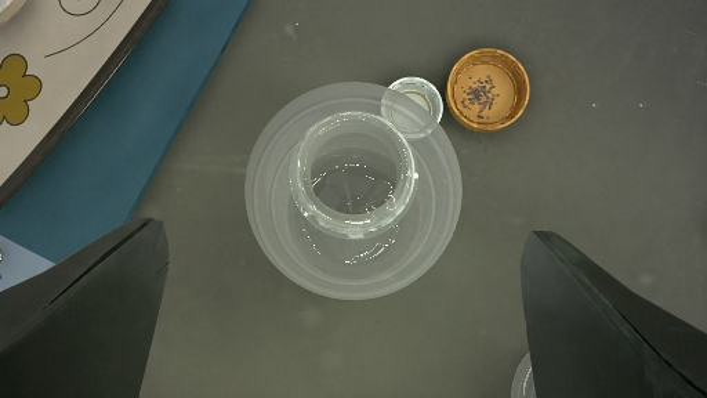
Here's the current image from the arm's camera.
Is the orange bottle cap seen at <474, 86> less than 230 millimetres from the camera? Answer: Nope
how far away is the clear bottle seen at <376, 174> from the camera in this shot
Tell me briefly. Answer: About 380 millimetres from the camera.
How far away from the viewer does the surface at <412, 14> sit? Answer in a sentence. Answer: The surface at <412, 14> sits about 388 millimetres away.
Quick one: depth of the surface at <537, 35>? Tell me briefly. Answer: Somewhere near 387 millimetres.
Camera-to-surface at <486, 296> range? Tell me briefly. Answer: Approximately 377 millimetres.
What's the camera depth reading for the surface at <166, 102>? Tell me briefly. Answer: About 379 millimetres from the camera.
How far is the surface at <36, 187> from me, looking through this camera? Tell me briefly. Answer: Somewhere near 376 millimetres.
